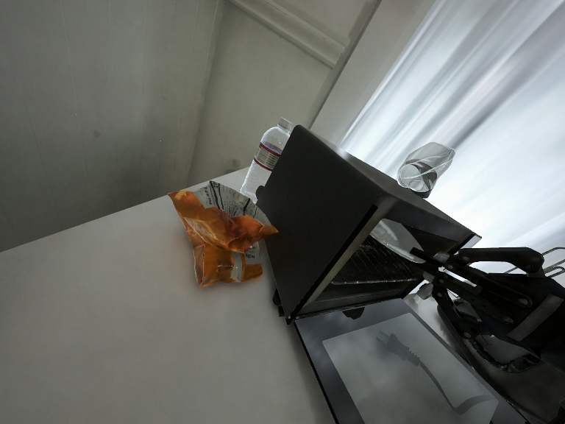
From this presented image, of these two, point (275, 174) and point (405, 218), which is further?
point (275, 174)

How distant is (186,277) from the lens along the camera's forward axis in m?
0.204

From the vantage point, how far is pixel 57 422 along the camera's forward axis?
0.104 m

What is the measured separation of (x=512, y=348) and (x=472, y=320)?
0.705ft

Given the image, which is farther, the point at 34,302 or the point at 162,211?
the point at 162,211

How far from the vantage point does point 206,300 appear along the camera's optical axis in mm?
195

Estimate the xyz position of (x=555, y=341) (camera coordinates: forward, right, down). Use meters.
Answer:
(0.154, 0.256, 0.122)

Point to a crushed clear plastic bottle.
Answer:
[430, 157]

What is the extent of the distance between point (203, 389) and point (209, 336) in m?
0.039

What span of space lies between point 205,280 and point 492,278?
331mm

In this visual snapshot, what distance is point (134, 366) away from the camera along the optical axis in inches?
5.30

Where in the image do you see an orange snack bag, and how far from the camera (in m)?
[221,225], 0.182 m

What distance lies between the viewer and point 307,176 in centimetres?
21.3

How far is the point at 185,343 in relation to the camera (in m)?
0.159

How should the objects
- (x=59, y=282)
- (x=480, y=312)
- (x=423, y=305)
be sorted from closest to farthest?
1. (x=59, y=282)
2. (x=480, y=312)
3. (x=423, y=305)

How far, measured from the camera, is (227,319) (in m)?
0.191

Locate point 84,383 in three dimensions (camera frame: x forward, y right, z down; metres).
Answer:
(0.118, -0.142, 0.123)

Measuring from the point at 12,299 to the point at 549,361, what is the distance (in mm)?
475

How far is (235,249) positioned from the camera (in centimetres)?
20.9
